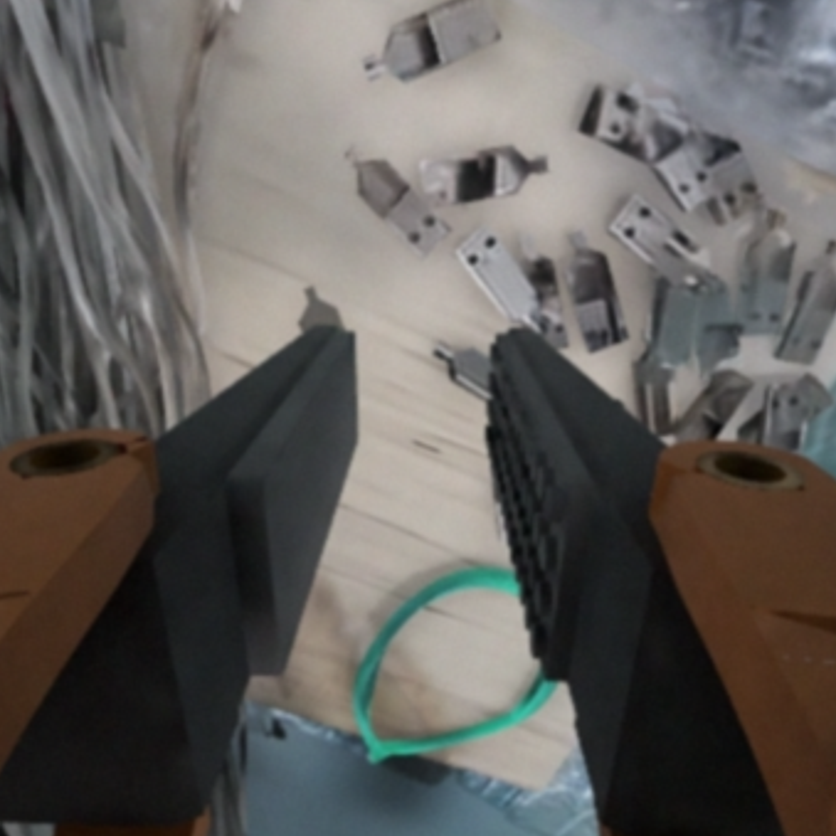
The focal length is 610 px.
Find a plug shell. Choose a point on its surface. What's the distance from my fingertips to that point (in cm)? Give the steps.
Where the fingertips would meet: pixel (421, 390), depth ≈ 10.7 cm
Plug shell: pixel (706, 139), depth ≈ 16.0 cm
Forward = object depth - fingertip depth = 16.0 - 10.7 = 5.3 cm
Right of the fingertips ≈ 7.5 cm
Down from the fingertips ≈ -7.4 cm
Straight-line distance = sqrt(forward^2 + right^2 + down^2) = sqrt(5.3^2 + 7.5^2 + (-7.4)^2) = 11.8 cm
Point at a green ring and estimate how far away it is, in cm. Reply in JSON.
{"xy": [533, 694], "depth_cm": 24.0}
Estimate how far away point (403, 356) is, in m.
0.19
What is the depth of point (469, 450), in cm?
20.6
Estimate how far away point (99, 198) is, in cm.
16.0
